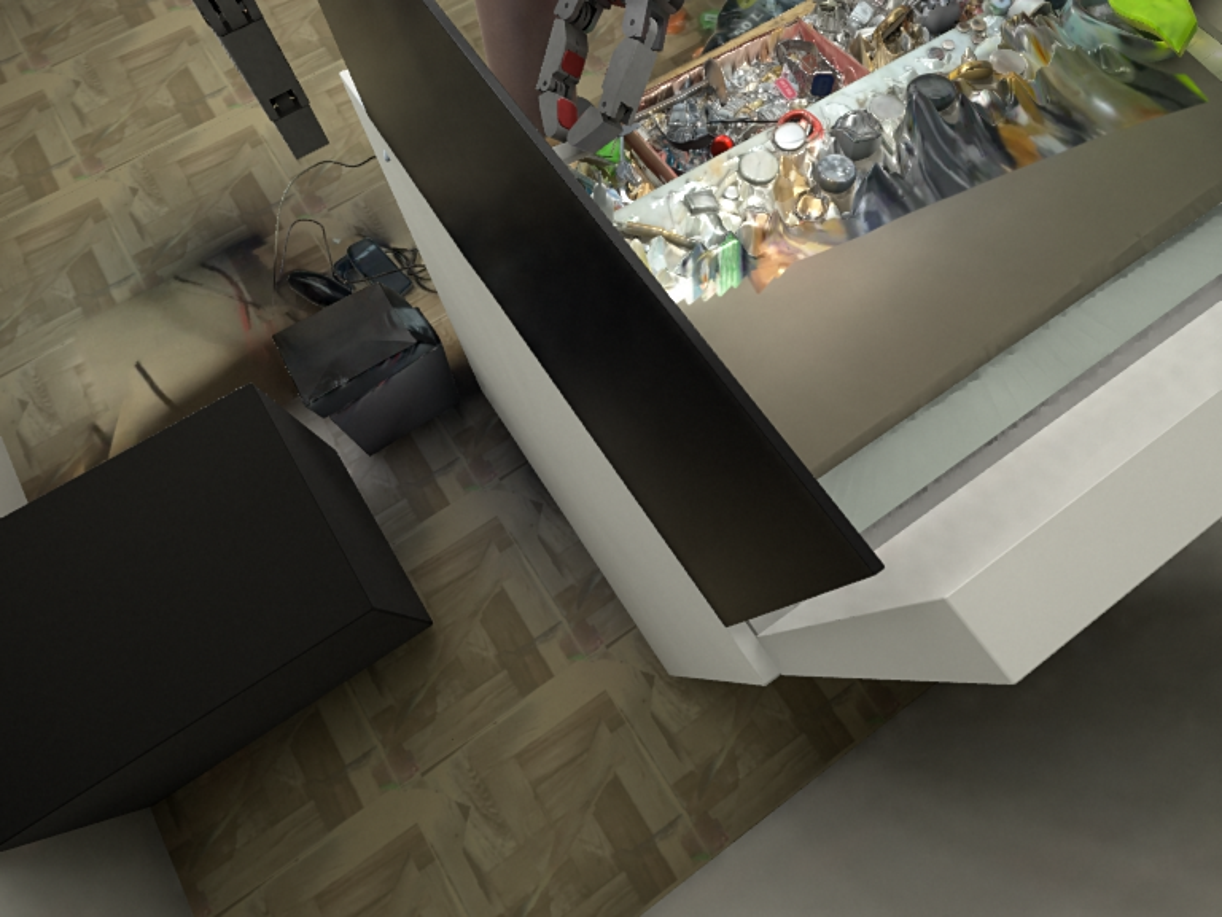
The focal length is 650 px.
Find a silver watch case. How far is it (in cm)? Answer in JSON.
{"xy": [793, 132], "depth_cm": 71.6}
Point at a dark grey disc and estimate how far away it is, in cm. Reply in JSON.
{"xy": [941, 94], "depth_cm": 69.0}
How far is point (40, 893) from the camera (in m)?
1.027
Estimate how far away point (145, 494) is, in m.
1.132
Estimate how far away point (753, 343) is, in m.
0.638
